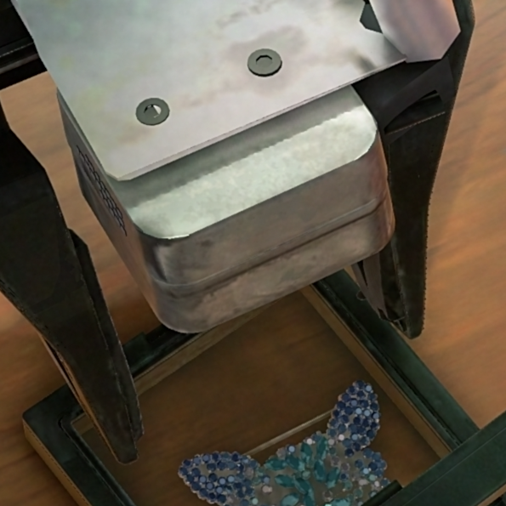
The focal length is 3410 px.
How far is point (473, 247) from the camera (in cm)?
67.9
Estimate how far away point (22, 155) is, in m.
0.587
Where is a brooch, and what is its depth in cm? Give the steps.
Position in the image: (249, 505)
Endpoints: (218, 504), (376, 432)
Apparent size = √((376 − 218)² + (504 − 432)²) = 174 px
Real size ≈ 3.3 cm
Depth = focal length × real size ÷ apparent size = 3410 × 3.3 ÷ 174 = 64.7 cm
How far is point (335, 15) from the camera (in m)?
0.539
